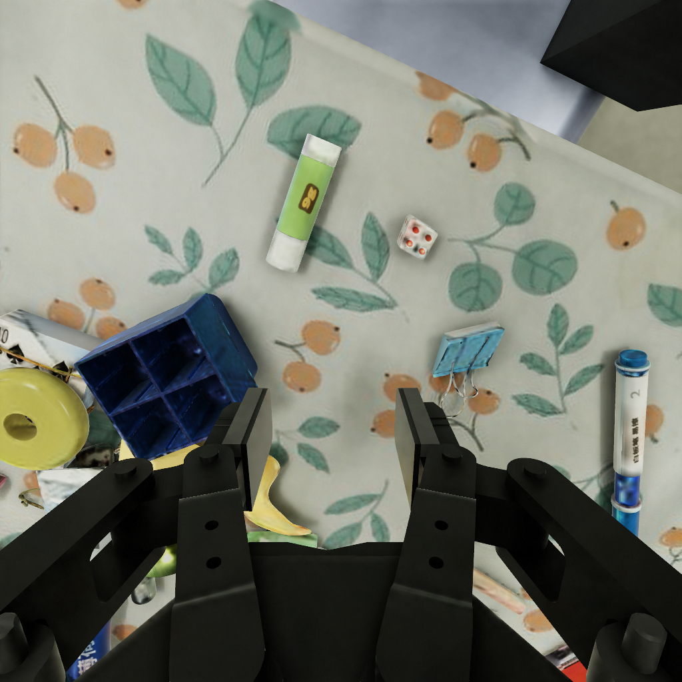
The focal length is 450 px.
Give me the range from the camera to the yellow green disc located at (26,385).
Its depth is about 0.246 m.
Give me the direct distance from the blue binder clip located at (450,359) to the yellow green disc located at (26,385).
Best guess: 0.236 m.
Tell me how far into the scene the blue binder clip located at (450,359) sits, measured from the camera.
It's 0.260 m away.
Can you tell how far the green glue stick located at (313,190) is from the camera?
Approximately 0.220 m.
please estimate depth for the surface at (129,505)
It's roughly 0.100 m from the lens.
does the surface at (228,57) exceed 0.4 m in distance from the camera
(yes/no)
No
